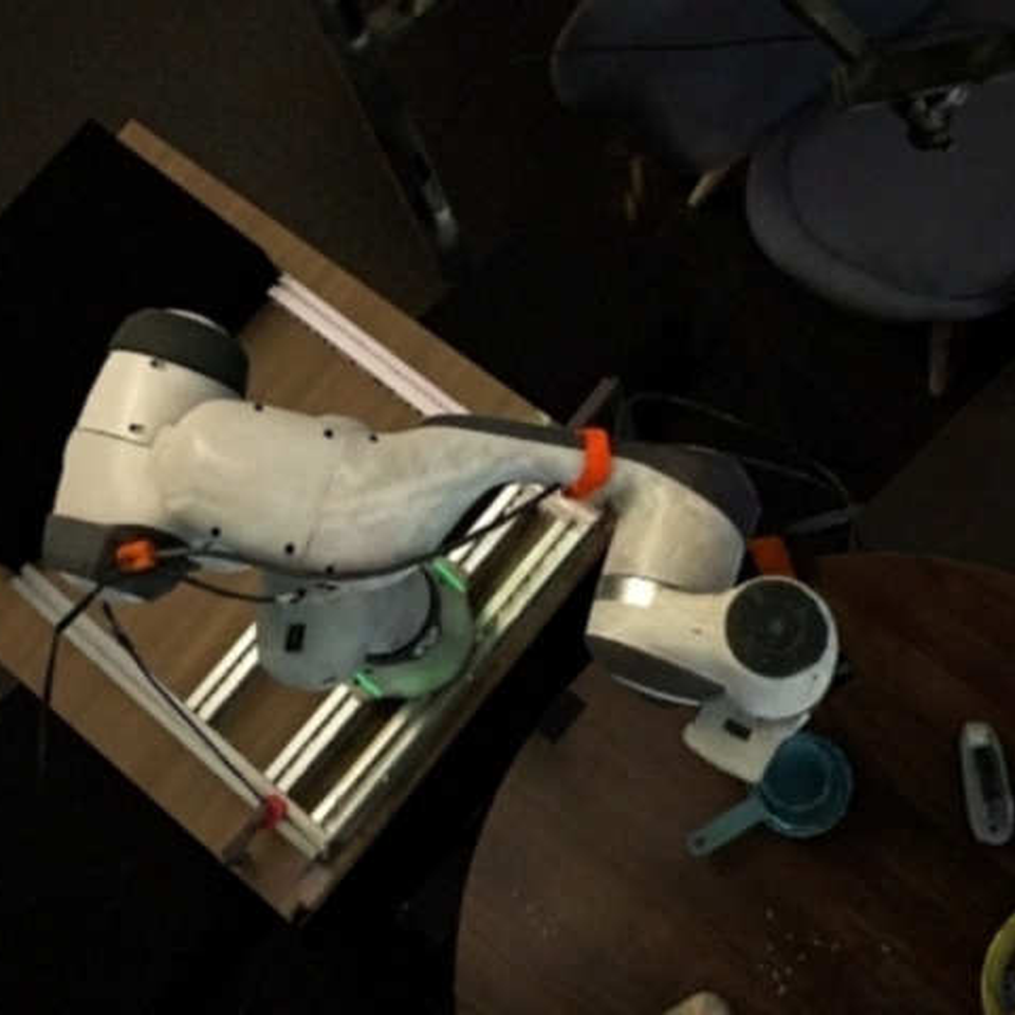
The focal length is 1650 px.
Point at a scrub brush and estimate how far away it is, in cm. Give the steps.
Pixel: (977, 777)
Edge pixels: (978, 723), (995, 843)
Span in the image = √((995 - 978)² + (843 - 723)²) = 121 px
Actual span ≈ 10.5 cm
Distance from the camera = focal length × actual span / span in the image = 1650 × 10.5 / 121 = 143.2 cm
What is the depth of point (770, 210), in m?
2.35
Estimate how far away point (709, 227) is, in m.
2.89
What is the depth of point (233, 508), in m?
1.10
